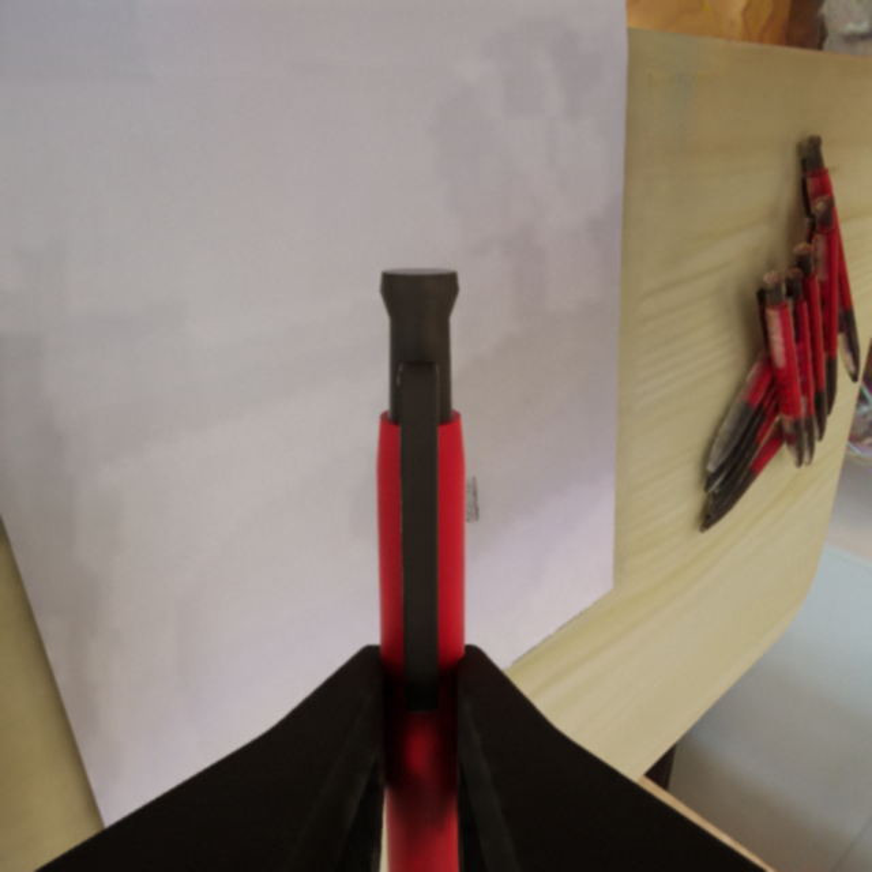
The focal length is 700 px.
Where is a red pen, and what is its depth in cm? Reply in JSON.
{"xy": [413, 797], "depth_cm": 9.0}
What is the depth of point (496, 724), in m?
0.063
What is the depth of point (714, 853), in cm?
4.1
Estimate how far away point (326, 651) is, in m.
0.211
